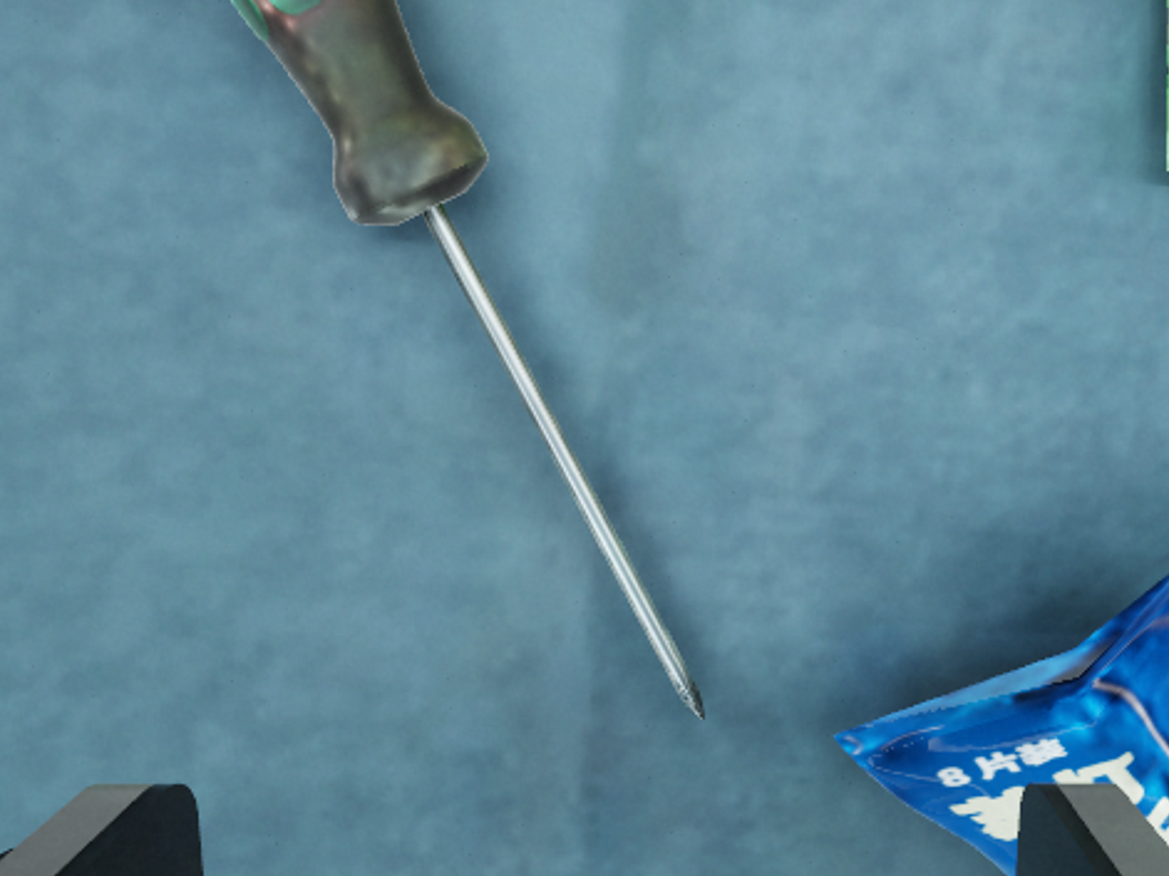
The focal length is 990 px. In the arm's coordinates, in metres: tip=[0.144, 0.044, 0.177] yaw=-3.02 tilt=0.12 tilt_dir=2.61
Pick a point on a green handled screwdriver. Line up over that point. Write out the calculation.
Green handled screwdriver: pixel (403, 165)
Spot straight below the gripper: (602, 550)
Gap right in the picture ≈ -0.026 m
Gap up in the picture ≈ 0.062 m
Picture right, in the arm's axes = (cos(yaw), sin(yaw)) = (cos(-3.02), sin(-3.02)) = (-0.993, -0.121)
Picture up, in the arm's axes = (-sin(yaw), cos(yaw)) = (0.121, -0.993)
Move = gap right × picture right + gap up × picture up = -0.026 × (-0.993, -0.121) + 0.062 × (0.121, -0.993) = (0.033, -0.058) m
Goal = tip + move = (0.144, 0.044) + (0.033, -0.058) = (0.177, -0.014) m
Length of the move = √(0.033² + (-0.058)²) = 0.067 m
Lined up before the move (within 0.02 m)? 0.067 ≥ 0.02, so no
